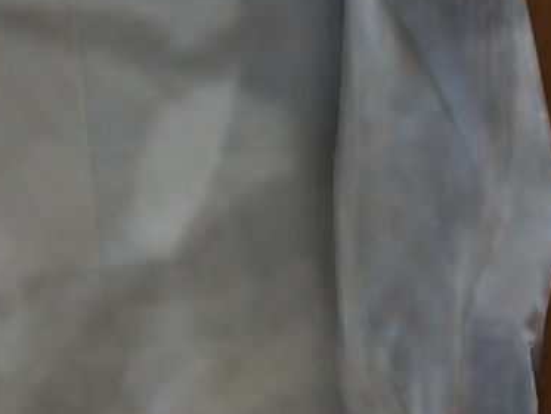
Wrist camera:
What's the camera's distance to the white tissue sheet near (300,160)?
[a] 10.3in [b] 16.7in [c] 3.9in [d] 6.3in
=> a
How far away does the spot at (200,161) sit from the point where this was shot?
[a] 10.2in [b] 17.8in
=> a
I'm checking: the spot at (173,256) further than 20in from the camera?
[a] Yes [b] No
=> b
From the camera's point of view, which is nearer: the spot at (405,198) or the spot at (253,289)?
[a] the spot at (253,289) [b] the spot at (405,198)
=> b
How far back from the lens is the spot at (71,9)?
[a] 15.9in [b] 9.5in [c] 26.6in [d] 44.4in
=> b
Please determine how far apart the spot at (117,104) and the white tissue sheet near (300,160) are.
[a] 0.3in [b] 0.1in [c] 1.4in [d] 0.7in
=> c
